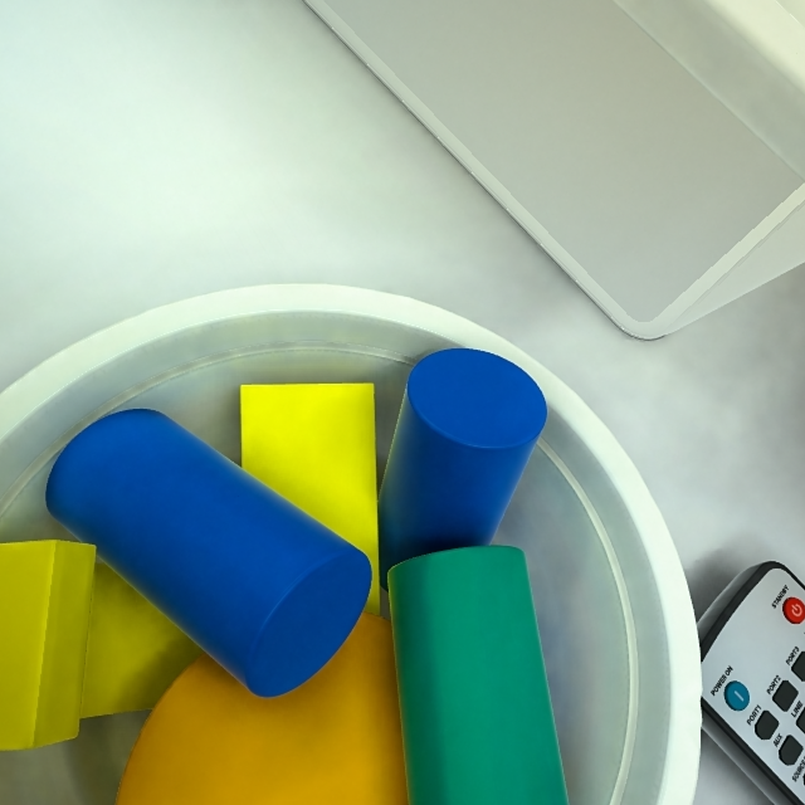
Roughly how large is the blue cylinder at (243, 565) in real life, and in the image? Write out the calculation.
Physical size ≈ 6.6 cm
Endpoints: (86, 427), (338, 649)
Apparent size = √((338 − 86)² + (649 − 427)²) = 336 px
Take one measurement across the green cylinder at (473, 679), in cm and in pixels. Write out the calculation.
Physical size ≈ 2.9 cm
Endpoints: (397, 686), (545, 673)
Apparent size = √((545 − 397)² + (686 − 673)²) = 149 px
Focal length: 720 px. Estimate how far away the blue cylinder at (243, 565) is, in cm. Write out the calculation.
Depth = focal length × physical size ÷ apparent size = 720 × 6.6 ÷ 336 = 14.1 cm
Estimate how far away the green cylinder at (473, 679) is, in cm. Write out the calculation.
Depth = focal length × physical size ÷ apparent size = 720 × 2.9 ÷ 149 = 14.0 cm
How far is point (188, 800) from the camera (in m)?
0.125
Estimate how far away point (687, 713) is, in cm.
14.4
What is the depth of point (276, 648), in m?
0.120
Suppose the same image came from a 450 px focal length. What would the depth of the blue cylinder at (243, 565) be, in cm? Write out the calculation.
Depth = focal length × physical size ÷ apparent size = 450 × 6.6 ÷ 336 = 8.8 cm
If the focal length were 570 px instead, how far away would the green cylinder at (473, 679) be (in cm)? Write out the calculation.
Depth = focal length × physical size ÷ apparent size = 570 × 2.9 ÷ 149 = 11.1 cm
